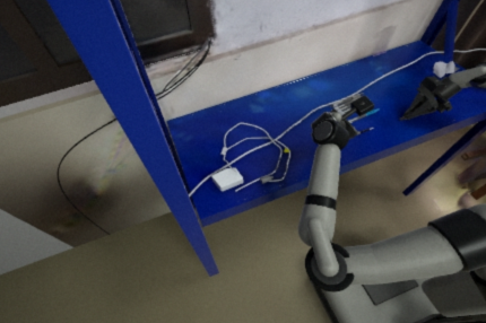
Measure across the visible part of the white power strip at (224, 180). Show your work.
Real span ≈ 7.6 cm
Edge pixels: (215, 185), (239, 173)
Span in pixels = √((239 - 215)² + (185 - 173)²) = 27 px
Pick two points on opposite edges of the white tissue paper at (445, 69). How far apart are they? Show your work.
Real span ≈ 8.6 cm
Edge pixels: (434, 70), (459, 68)
Span in pixels = √((459 - 434)² + (70 - 68)²) = 25 px
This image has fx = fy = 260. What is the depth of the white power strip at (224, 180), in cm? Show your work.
Depth = focal length × real span / span in pixels = 260 × 7.6 / 27 = 73.2 cm
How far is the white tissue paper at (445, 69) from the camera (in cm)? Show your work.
Depth = focal length × real span / span in pixels = 260 × 8.6 / 25 = 89.4 cm
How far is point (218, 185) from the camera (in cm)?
73.6
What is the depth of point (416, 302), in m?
0.979
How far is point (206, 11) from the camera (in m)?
0.709
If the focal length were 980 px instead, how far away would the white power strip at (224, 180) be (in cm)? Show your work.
Depth = focal length × real span / span in pixels = 980 × 7.6 / 27 = 275.9 cm
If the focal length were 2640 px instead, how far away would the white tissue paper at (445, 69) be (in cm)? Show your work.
Depth = focal length × real span / span in pixels = 2640 × 8.6 / 25 = 908.2 cm
